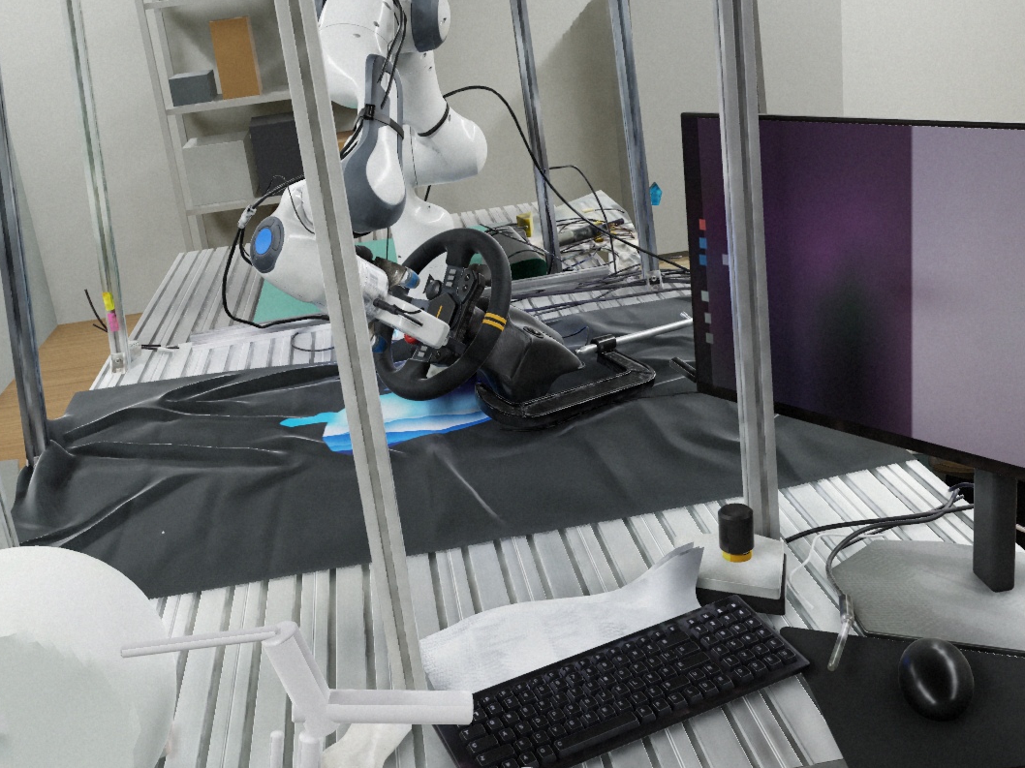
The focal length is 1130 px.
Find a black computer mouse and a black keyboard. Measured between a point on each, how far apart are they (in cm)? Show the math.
Black computer mouse: pixel (948, 676), depth: about 96.7 cm
Black keyboard: pixel (540, 713), depth: about 101.1 cm
Offset in the image plane: about 35.1 cm
Depth offset = 101.1 - 96.7 = 4.4 cm
Total distance = sqrt(offset in the image plane^2 + depth offset^2) = sqrt(35.1^2 + 4.4^2) = 35.4 cm
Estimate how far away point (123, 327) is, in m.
2.153
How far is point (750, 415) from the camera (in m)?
1.188
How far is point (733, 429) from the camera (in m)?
1.565
